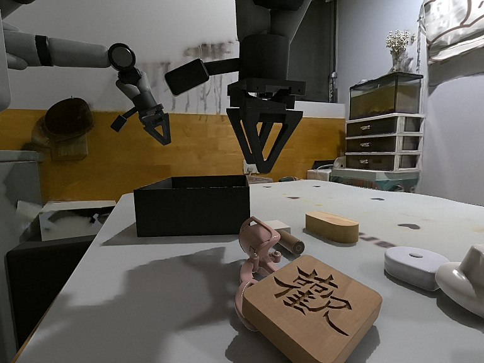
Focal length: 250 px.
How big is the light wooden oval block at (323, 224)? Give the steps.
Real size ≈ 7.6 cm
Opposite edges: (305, 219), (358, 235)
Size in the image = sqrt((358 - 305)^2 + (235 - 219)^2) = 55 px
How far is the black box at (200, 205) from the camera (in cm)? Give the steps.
Real size ≈ 16.3 cm
Opposite edges: (134, 207), (250, 204)
Size in the image = sqrt((250 - 134)^2 + (207 - 204)^2) = 116 px
Depth = focal length * real size / size in the image = 250 * 16.3 / 116 = 35.1 cm
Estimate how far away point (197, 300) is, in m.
0.20
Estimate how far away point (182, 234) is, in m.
0.36
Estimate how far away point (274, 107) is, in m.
0.26
